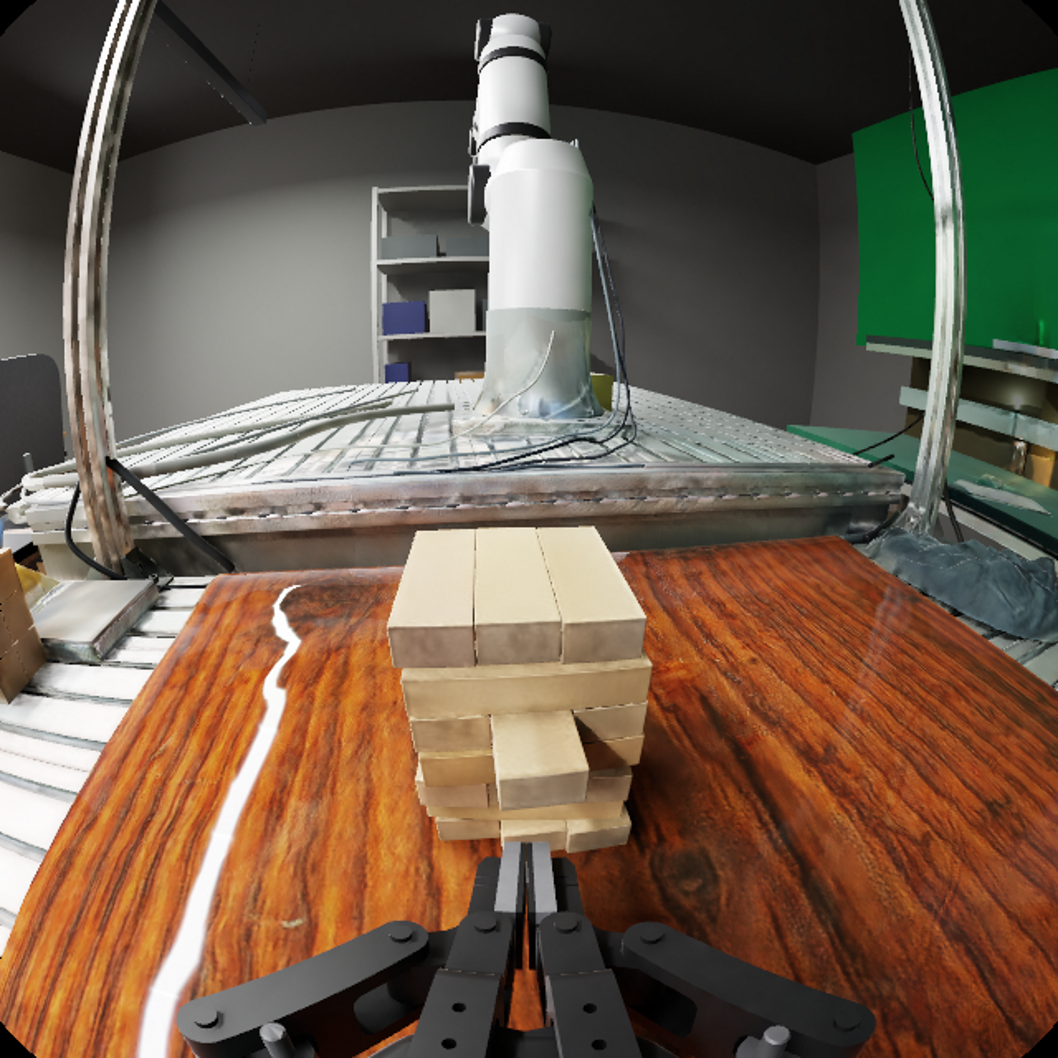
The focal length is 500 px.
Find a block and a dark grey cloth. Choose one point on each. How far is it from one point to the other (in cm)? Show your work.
Block: pixel (538, 696), depth ≈ 14.2 cm
Dark grey cloth: pixel (1019, 600), depth ≈ 27.1 cm
Offset in the image plane ≈ 41.0 cm
Depth offset = 27.1 - 14.2 = 12.9 cm
Distance = √(offset in the image plane² + depth offset²) = √(41.0² + 12.9²) = 43.0 cm
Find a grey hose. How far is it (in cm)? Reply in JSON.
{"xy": [161, 465], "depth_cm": 35.8}
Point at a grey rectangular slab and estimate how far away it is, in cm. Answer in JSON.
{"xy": [73, 609], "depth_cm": 27.6}
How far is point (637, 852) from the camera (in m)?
0.165
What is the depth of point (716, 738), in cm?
22.4
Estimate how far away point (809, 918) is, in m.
0.123
